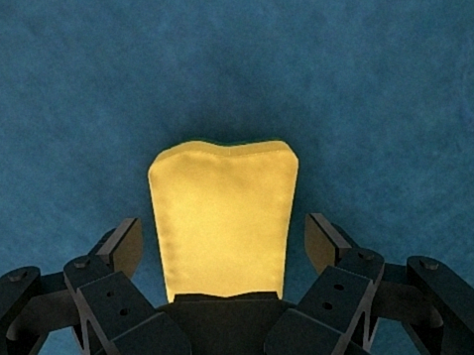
### In a straight line, how far is the point at (15,236) from the fingertips? Report lengths in mm. Use a full sentence.
Right now, the point at (15,236) is 138 millimetres from the gripper tips.

### Tell me whether the point at (305,50) sits left of the fingers.
No

### Along the tool's pointing axis, how far past the tip is the point at (305,50)? Report lengths in mm. Use a full sentence.
Only counting the approach direction, the point at (305,50) is forward of the fingertip plane by 10 millimetres.

